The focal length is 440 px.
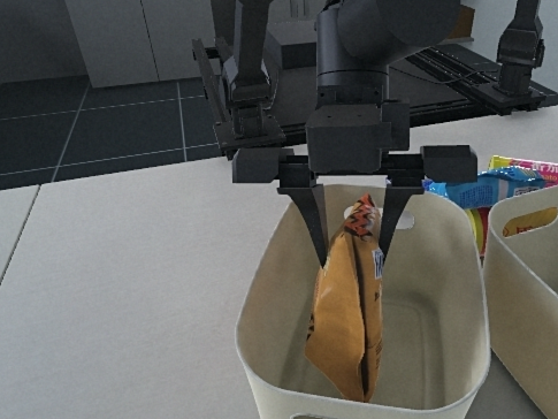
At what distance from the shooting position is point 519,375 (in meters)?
0.410

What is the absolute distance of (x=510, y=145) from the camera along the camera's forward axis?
814mm

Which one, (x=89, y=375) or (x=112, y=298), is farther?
(x=112, y=298)

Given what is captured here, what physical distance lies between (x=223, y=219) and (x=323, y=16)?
412 mm

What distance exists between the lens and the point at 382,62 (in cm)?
29.3

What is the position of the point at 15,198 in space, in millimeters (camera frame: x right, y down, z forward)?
(-424, -20, 782)

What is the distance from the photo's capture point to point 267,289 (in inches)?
15.73

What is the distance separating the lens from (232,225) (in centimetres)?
67.6

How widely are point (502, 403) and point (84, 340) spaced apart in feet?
1.454

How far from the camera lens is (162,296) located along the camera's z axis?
569 millimetres

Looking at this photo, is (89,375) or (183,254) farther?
(183,254)

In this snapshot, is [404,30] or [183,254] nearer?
[404,30]

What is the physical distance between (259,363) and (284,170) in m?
0.161

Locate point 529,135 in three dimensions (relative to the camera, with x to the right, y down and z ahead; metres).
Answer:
(0.509, -0.151, 0.843)

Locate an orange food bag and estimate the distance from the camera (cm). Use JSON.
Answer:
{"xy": [341, 283], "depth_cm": 33.1}

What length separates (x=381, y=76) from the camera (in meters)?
0.326

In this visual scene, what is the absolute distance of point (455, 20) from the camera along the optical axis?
0.253 meters

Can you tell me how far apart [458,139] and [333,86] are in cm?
61.4
